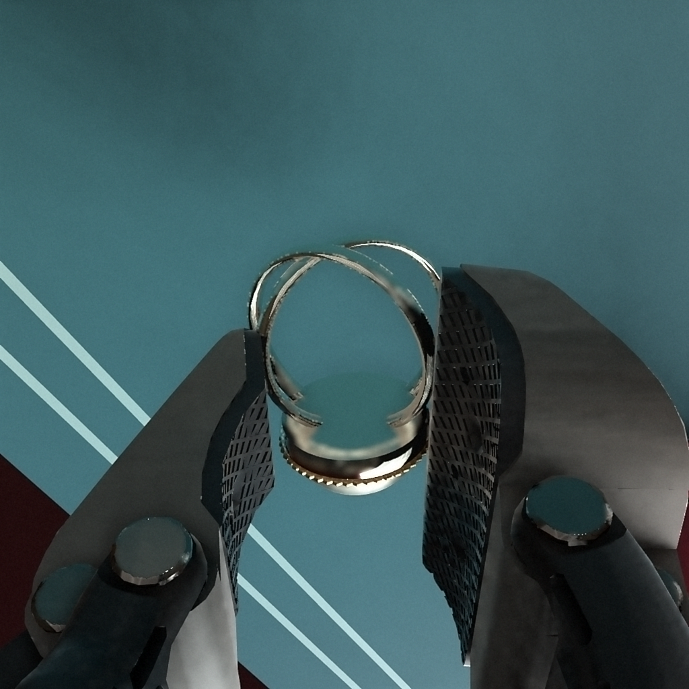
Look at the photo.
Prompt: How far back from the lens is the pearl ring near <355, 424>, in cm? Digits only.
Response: 12.7

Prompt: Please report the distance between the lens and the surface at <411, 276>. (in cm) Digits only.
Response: 16.6

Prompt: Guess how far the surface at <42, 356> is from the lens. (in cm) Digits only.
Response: 18.1

